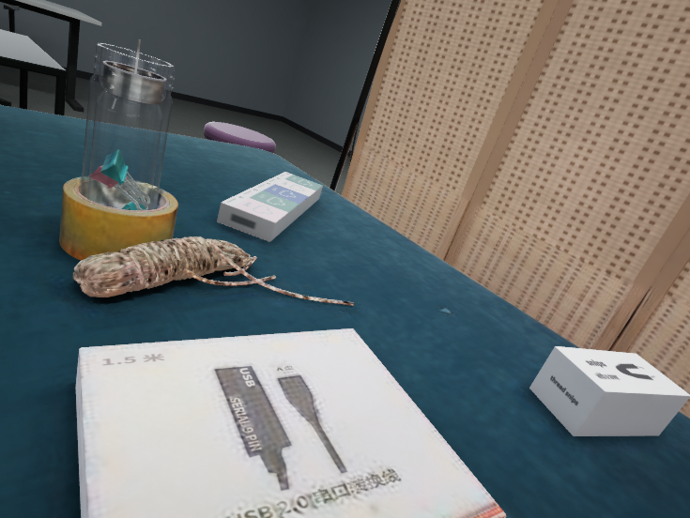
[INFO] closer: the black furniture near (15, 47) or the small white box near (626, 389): The small white box.
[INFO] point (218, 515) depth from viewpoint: 19.3 centimetres.
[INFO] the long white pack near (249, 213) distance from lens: 55.8 centimetres.
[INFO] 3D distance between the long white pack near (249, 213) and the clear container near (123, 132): 20.9 centimetres.
